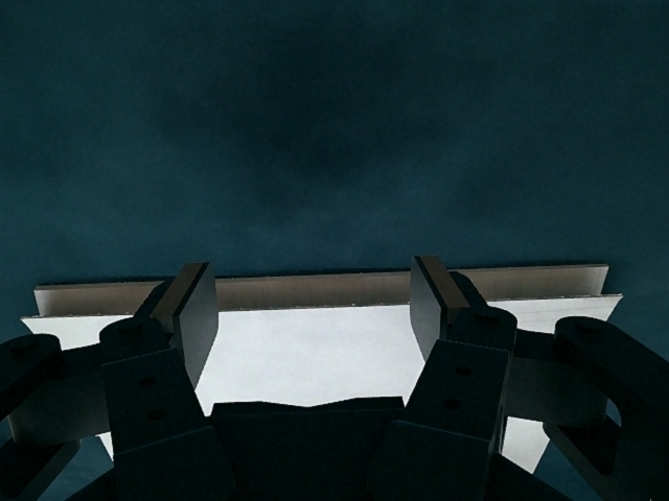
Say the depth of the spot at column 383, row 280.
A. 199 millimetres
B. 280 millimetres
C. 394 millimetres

A.

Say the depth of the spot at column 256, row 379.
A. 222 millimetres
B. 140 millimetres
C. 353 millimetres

A.

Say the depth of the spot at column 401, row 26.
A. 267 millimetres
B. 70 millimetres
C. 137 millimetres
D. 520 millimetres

C.

